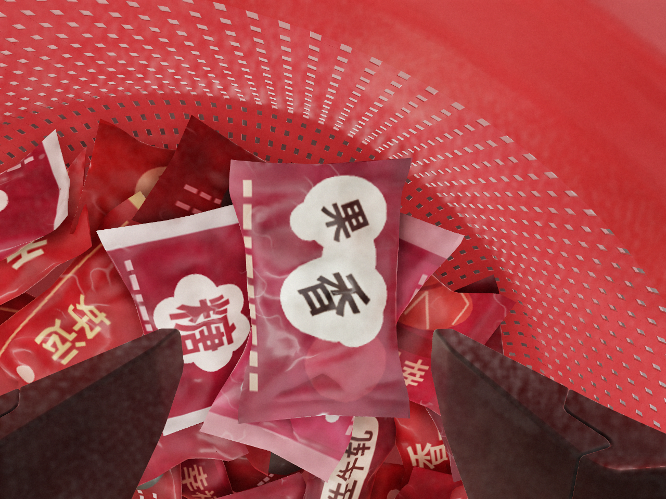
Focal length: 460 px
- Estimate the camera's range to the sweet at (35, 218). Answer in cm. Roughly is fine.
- 14 cm
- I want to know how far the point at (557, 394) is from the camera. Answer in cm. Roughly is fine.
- 7 cm
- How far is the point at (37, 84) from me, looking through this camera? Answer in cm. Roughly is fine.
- 13 cm
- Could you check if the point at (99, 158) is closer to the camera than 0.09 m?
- No
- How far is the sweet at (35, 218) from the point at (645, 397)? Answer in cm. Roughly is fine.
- 19 cm
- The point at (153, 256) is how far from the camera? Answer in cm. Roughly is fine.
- 14 cm
